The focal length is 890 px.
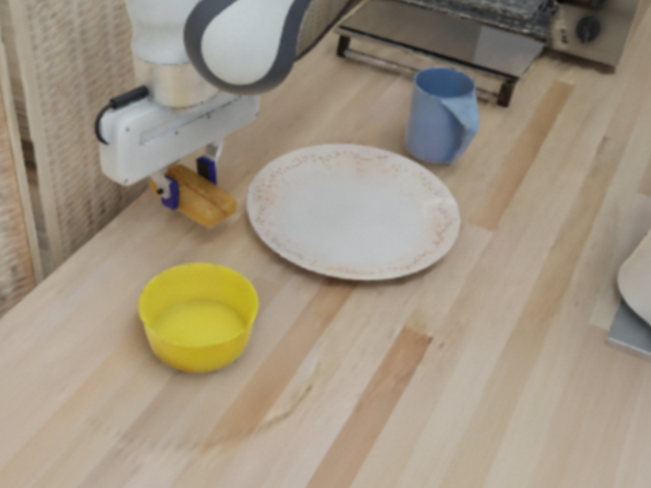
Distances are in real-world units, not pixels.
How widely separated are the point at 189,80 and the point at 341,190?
29.0 centimetres

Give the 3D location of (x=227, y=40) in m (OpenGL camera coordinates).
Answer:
(-0.083, 0.173, -0.748)

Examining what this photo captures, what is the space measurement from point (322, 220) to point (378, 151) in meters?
0.147

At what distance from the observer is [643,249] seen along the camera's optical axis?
94.5cm

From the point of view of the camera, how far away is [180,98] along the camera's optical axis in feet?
2.899

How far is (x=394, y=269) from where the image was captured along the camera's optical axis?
977 millimetres

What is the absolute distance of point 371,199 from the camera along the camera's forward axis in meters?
1.092

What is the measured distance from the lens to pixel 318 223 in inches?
41.26

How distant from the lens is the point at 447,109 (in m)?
1.107

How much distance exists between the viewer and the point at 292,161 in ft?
3.666

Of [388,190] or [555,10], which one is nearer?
[388,190]

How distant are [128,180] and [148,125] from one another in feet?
0.195

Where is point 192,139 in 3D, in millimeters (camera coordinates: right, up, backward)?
(-143, 112, -945)

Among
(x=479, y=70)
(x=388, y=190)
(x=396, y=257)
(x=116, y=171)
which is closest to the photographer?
(x=116, y=171)

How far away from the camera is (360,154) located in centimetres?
114.1

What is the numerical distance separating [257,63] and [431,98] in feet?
1.292

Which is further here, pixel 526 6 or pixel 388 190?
pixel 526 6
